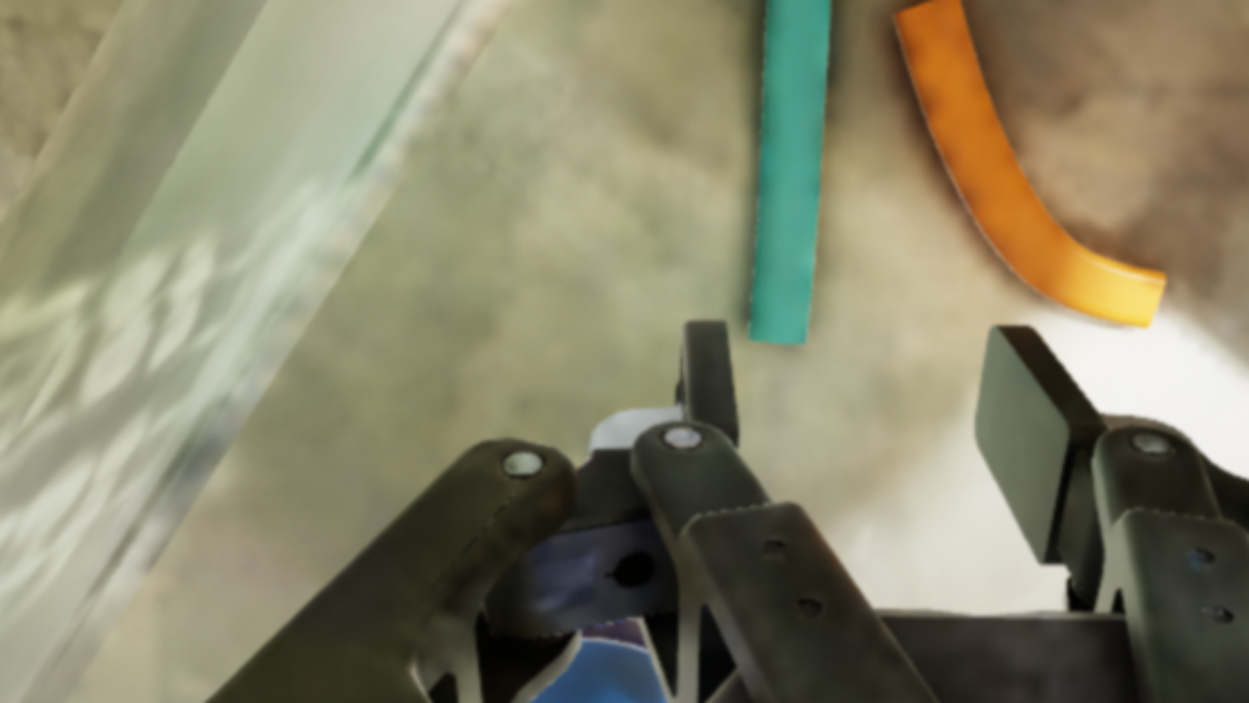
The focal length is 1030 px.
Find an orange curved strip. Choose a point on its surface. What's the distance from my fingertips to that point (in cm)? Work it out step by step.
Where the fingertips would meet: at (851, 371), depth ≈ 17.1 cm
Orange curved strip: at (933, 70), depth ≈ 25.2 cm
Ahead = object depth − fingertip depth = 25.2 − 17.1 = 8.1 cm
Right of the fingertips ≈ 3.1 cm
Down from the fingertips ≈ -7.2 cm
Distance = √(ahead² + right² + down²) = √(8.1² + 3.1² + (-7.2)²) = 11.3 cm
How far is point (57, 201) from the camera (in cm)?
12.2
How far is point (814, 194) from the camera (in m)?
0.263
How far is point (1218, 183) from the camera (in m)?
0.271
